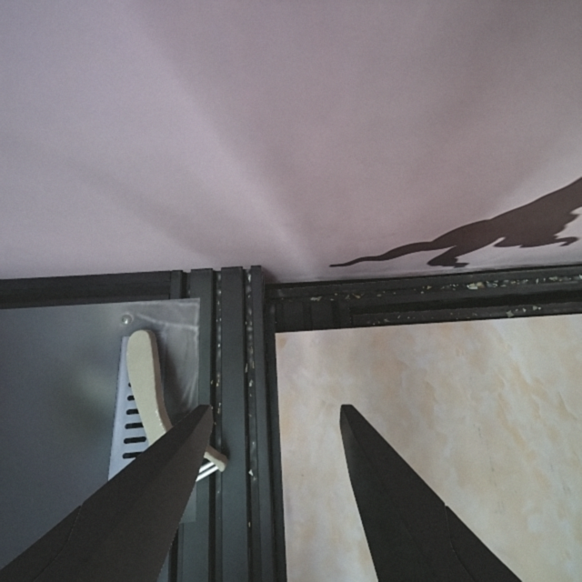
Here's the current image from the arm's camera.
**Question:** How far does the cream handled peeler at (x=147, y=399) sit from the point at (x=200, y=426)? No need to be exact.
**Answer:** About 12 cm, straight-line.

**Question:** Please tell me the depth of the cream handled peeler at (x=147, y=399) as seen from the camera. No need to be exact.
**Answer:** 15 cm from the camera.

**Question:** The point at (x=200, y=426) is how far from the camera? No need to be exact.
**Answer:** 6 cm.

